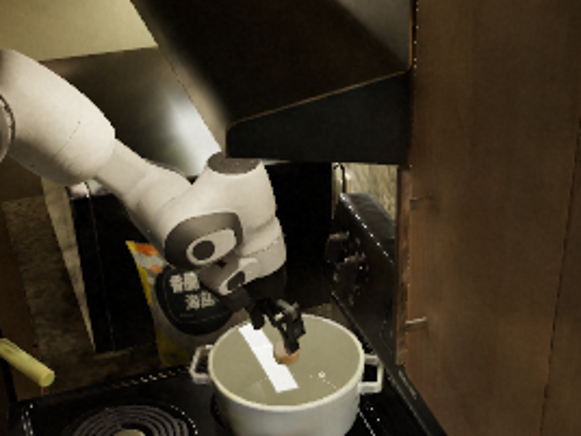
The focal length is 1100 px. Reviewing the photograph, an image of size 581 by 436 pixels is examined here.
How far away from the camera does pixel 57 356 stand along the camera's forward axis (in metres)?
2.079

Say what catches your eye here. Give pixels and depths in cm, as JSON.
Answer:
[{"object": "white pot", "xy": [324, 424], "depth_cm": 167.8}]

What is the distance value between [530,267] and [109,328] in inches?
53.99

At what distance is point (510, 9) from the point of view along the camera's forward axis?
73.2 centimetres

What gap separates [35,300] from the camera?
88.25 inches

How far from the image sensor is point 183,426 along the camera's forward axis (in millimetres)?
1783

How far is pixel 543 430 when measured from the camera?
788 mm

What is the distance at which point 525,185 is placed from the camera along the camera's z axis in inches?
29.63

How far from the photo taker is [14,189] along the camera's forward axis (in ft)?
8.480

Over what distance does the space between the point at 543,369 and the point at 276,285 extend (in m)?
0.854

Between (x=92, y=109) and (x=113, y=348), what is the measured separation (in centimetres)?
84.5

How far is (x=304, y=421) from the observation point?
1.659 meters

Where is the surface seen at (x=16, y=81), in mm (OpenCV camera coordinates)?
(-298, -148, 1263)

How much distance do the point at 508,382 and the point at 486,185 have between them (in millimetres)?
156

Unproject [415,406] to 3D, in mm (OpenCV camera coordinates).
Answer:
(183, 277, 1590)
